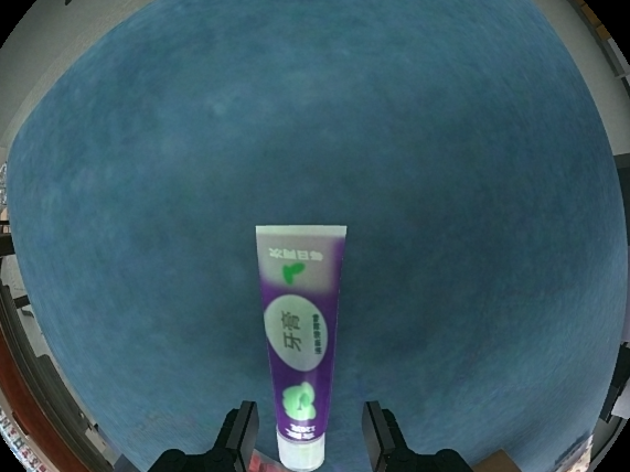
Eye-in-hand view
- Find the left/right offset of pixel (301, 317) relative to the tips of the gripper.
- 0.2in to the left
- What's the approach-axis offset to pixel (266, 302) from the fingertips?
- 1.1in
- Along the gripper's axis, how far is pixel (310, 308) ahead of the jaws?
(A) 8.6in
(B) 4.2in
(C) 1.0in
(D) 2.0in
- C
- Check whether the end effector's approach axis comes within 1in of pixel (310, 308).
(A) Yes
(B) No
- B
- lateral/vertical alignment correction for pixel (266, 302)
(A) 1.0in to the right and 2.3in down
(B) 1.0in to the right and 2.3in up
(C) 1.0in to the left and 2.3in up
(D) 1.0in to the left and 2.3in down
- C
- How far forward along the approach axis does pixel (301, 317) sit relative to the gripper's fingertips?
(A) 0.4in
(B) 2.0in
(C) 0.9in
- C
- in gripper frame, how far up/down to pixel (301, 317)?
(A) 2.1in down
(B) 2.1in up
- B
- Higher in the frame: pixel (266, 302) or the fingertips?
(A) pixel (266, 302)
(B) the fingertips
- A
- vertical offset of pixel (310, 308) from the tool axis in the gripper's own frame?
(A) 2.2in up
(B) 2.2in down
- A
